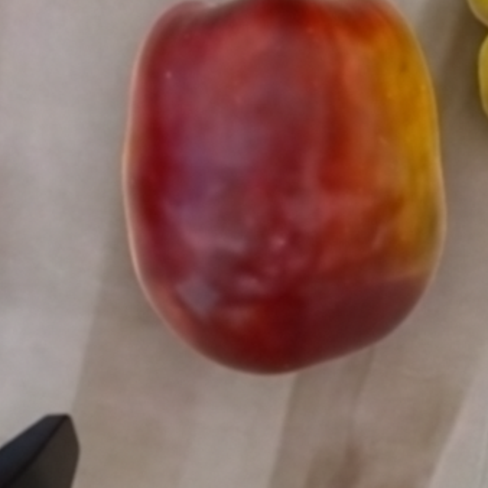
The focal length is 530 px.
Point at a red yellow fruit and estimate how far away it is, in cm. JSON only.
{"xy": [244, 218], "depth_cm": 9.8}
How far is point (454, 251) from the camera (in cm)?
17.2
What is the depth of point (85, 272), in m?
0.175
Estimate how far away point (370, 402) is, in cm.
18.5
